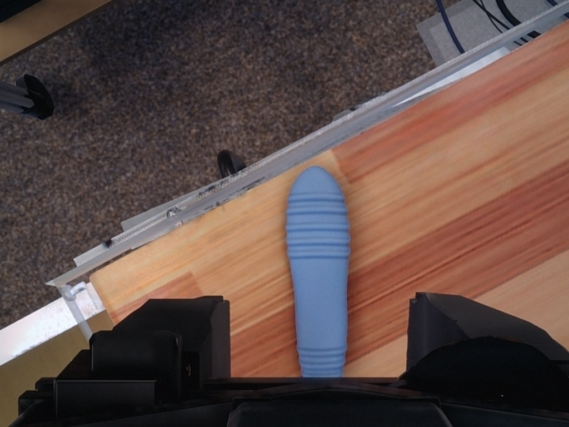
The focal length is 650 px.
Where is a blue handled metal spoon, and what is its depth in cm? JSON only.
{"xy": [314, 306], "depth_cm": 23.6}
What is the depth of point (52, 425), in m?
0.086
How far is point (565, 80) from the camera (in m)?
0.240
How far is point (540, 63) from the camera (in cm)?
23.9
